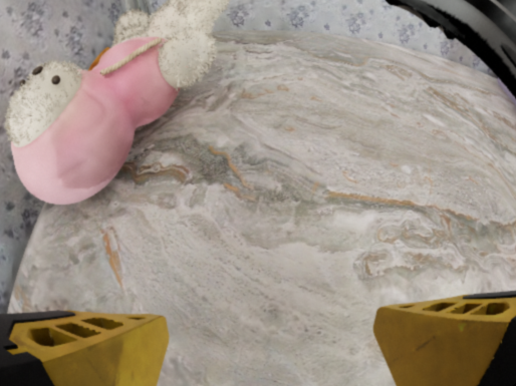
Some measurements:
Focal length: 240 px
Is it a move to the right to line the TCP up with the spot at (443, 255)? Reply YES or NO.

YES

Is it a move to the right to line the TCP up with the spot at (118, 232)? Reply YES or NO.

NO

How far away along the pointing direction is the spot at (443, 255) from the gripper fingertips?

Approximately 0.059 m.

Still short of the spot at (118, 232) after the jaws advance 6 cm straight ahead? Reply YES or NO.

YES

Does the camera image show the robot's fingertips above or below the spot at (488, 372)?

Above.

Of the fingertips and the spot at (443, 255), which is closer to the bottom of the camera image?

The fingertips.

